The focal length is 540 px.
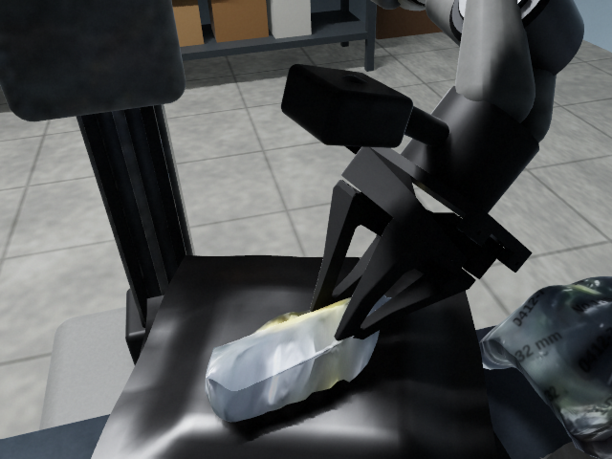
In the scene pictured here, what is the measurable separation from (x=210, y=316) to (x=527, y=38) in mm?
242

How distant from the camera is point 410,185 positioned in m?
0.268

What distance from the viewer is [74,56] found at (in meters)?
0.492

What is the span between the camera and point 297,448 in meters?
0.274

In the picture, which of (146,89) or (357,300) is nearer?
(357,300)

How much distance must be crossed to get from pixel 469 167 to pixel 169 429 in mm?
204

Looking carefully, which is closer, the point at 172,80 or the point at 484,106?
the point at 484,106

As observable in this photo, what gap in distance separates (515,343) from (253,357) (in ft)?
0.629

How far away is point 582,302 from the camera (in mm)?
377

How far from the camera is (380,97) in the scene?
21.7 centimetres

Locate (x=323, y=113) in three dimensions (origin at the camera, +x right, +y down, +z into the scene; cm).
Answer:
(0.7, -4.6, 21.3)

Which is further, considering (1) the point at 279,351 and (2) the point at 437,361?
(2) the point at 437,361

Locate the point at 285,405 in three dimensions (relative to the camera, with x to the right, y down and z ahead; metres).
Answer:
(-0.011, 0.095, 0.292)

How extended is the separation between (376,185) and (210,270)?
6.60 inches

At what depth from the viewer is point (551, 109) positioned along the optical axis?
284 millimetres

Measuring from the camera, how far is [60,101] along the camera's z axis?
511 mm

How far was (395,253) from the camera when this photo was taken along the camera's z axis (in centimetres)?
26.0
